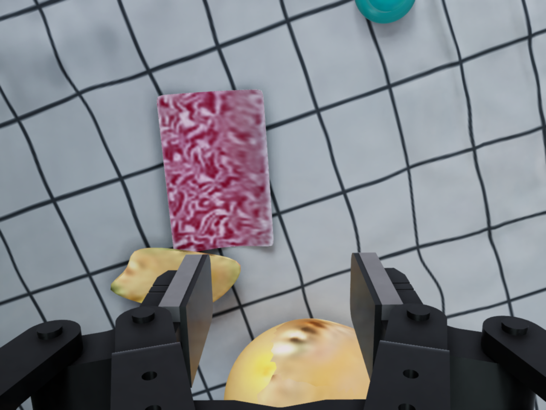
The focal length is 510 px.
how far between the pink marbled block near (222, 206) and the surface at (288, 325)
(Unit: centimetres)
7.4
How far do you reckon the surface at (430, 336) is from the surface at (498, 369)? (Unit: centimetres)
1.5
How far does the pink marbled block near (222, 206) lie from the point of view of this shot? (Unit: centimetres)
28.4
